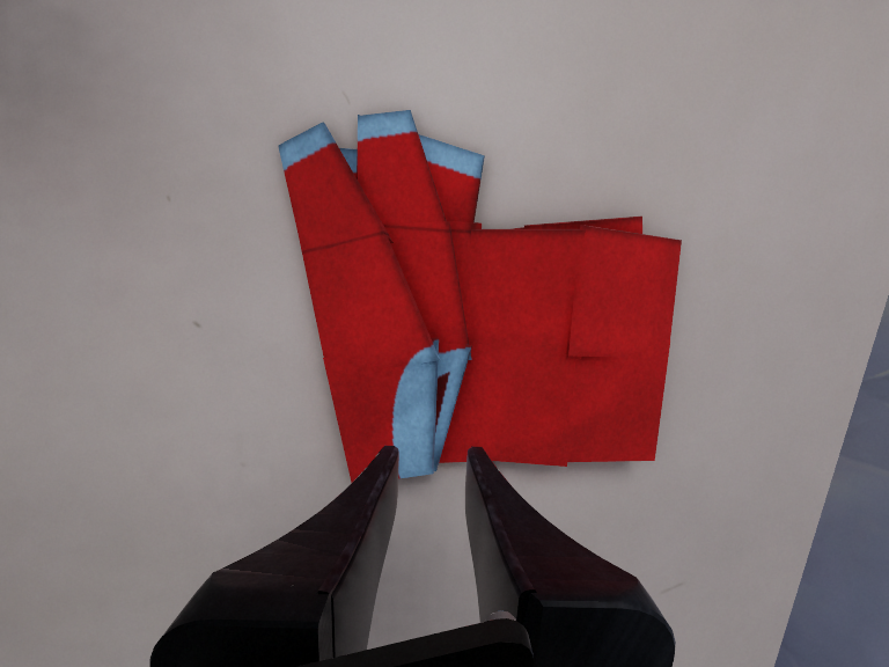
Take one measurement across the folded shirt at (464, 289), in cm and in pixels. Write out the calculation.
Actual span ≈ 24.5 cm
Edge pixels: (312, 301), (678, 274)
Apparent span = √((678 - 312)² + (301 - 274)²) = 367 px
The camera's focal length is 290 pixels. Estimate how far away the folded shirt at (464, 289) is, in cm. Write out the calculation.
Distance from the camera = focal length × actual span / apparent span = 290 × 24.5 / 367 = 19.4 cm
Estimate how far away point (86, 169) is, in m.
0.170
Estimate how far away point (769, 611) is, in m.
0.272
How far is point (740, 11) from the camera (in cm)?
21.0
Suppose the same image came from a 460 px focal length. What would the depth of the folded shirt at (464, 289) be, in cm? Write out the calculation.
Distance from the camera = focal length × actual span / apparent span = 460 × 24.5 / 367 = 30.7 cm
